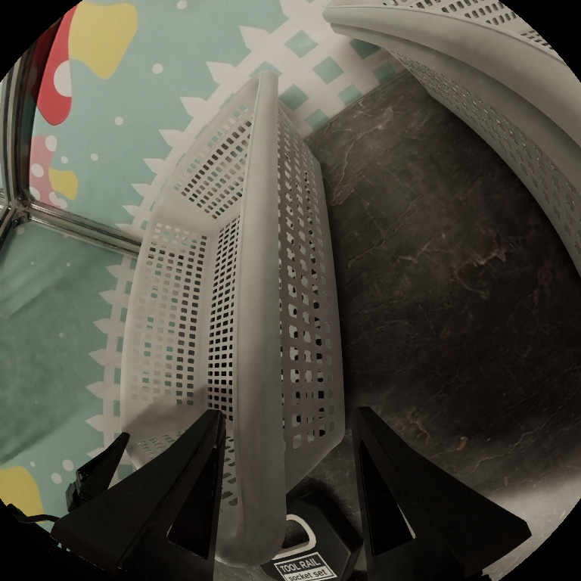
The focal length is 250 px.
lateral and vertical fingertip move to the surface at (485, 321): Right: 10.9 centimetres and up: 3.0 centimetres
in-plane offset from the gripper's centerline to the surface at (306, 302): Right: 1.6 centimetres and up: 0.3 centimetres
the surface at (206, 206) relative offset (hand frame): Left: 11.5 centimetres, up: 7.4 centimetres and forward: 28.2 centimetres
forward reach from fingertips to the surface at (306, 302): 11.1 centimetres
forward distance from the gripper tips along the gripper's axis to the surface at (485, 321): 2.5 centimetres
